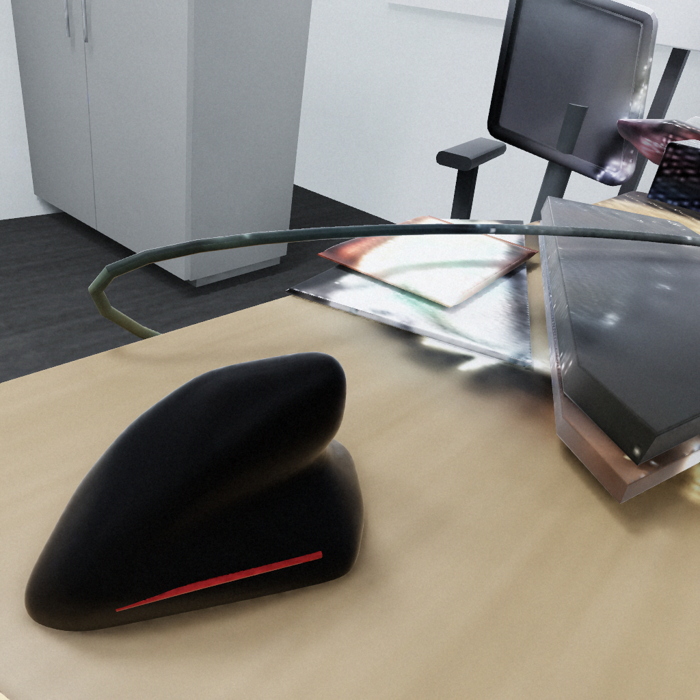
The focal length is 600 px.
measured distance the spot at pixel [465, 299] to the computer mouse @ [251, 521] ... 237 mm.
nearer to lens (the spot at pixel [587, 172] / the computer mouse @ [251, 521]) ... The computer mouse @ [251, 521].
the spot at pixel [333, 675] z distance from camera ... 153 mm.
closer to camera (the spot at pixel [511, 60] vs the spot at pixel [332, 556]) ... The spot at pixel [332, 556].
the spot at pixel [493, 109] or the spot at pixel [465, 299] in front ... The spot at pixel [465, 299].
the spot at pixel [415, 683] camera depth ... 154 mm.
